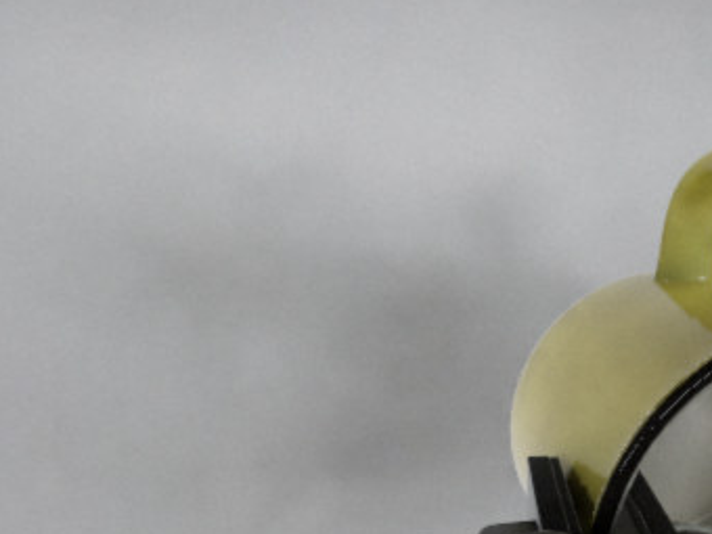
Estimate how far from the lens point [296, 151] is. 27.0 centimetres
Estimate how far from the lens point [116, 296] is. 27.7 centimetres
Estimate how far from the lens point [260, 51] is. 26.5 centimetres
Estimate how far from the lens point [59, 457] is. 28.6 centimetres
